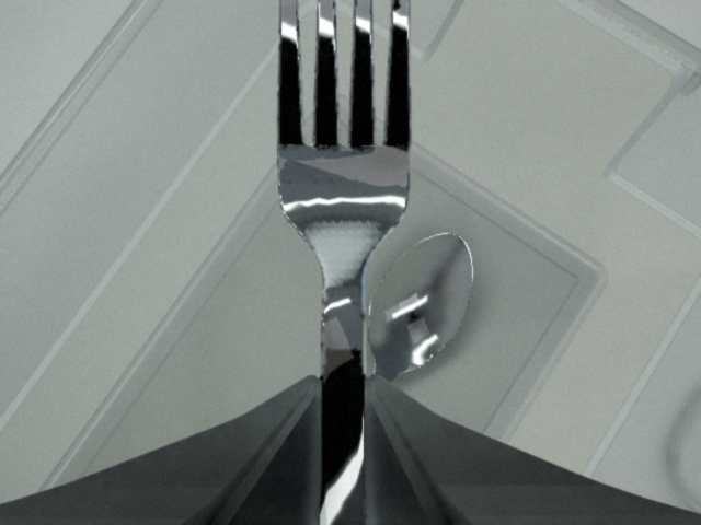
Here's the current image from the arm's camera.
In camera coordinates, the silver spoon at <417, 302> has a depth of two hundred forty-six millimetres.
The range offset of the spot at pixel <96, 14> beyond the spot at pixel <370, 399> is one hundred ninety-eight millimetres.
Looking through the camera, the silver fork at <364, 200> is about one hundred five millimetres away.
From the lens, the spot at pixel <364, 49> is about one hundred two millimetres away.
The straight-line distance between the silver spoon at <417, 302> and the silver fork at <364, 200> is one hundred forty-seven millimetres.
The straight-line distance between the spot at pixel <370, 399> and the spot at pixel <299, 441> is fourteen millimetres.
